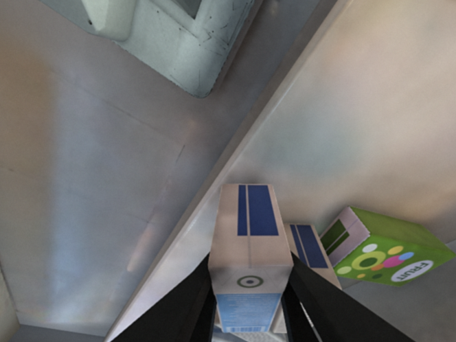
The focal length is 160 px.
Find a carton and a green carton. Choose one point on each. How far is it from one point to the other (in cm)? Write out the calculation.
Carton: pixel (242, 282), depth: about 7.6 cm
Green carton: pixel (375, 249), depth: about 13.3 cm
Gap across the image: about 11.1 cm
Depth gap = 13.3 - 7.6 = 5.7 cm
Total distance = sqrt(gap across the image^2 + depth gap^2) = sqrt(11.1^2 + 5.7^2) = 12.5 cm
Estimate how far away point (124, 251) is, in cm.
152.8
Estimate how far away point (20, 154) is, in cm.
97.4
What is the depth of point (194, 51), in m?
0.50
